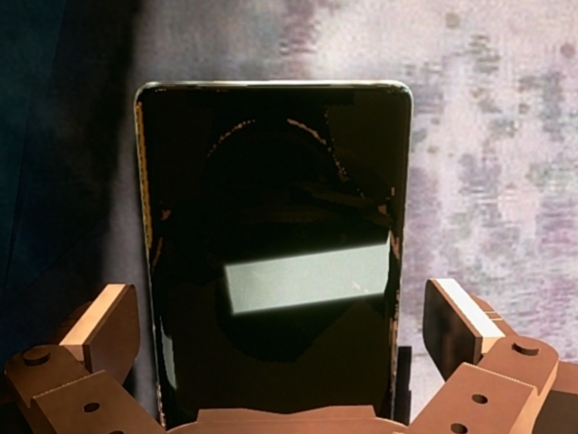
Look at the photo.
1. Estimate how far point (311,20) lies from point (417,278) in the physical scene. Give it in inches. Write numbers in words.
Three inches
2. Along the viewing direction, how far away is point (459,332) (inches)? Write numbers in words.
Five inches
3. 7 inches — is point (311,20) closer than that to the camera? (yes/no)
Yes
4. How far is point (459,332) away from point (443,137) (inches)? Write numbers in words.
Two inches
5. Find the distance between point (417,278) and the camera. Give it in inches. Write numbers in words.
Six inches
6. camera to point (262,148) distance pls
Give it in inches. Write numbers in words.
Five inches
